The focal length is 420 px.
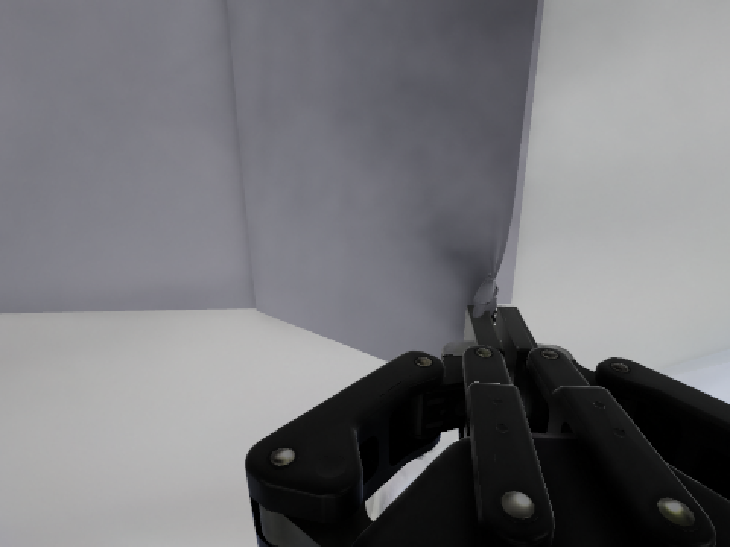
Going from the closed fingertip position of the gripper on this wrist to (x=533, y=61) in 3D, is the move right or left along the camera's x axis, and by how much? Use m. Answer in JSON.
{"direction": "right", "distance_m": 0.046}

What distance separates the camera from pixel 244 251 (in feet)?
0.869

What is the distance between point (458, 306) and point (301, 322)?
107 millimetres

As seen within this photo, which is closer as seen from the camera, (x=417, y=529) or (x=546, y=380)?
(x=417, y=529)

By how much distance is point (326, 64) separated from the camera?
188 mm

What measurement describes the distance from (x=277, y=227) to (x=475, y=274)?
0.400 feet

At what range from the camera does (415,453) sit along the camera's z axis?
118 millimetres

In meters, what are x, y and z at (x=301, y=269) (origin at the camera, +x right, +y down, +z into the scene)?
(-0.034, -0.002, 0.234)

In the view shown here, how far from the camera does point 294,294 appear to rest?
244 mm

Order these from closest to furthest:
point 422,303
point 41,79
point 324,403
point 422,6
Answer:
point 324,403 → point 422,6 → point 422,303 → point 41,79

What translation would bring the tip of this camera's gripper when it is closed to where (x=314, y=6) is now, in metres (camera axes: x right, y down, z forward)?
(-0.073, -0.138, 0.018)

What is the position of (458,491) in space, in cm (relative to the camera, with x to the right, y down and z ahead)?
(1.8, 4.2, 7.8)

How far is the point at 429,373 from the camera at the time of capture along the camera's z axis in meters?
0.114

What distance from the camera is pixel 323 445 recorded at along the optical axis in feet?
0.291

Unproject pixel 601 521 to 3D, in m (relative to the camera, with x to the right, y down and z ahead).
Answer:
(0.042, 0.044, 0.070)

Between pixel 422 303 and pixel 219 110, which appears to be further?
pixel 219 110

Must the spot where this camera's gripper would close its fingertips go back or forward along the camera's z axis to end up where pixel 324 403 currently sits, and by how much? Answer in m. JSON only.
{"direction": "back", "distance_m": 0.064}

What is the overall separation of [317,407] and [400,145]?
4.49 inches

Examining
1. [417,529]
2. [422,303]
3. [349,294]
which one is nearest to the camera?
[417,529]

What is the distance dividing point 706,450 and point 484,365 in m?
0.059

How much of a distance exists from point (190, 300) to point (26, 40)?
0.506ft

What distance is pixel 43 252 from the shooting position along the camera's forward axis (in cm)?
26.4

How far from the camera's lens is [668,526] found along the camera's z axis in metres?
0.062

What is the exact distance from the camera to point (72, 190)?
0.253 metres

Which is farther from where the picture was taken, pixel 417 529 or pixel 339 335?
pixel 339 335

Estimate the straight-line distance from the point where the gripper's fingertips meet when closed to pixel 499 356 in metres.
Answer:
0.048

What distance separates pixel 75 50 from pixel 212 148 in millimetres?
77
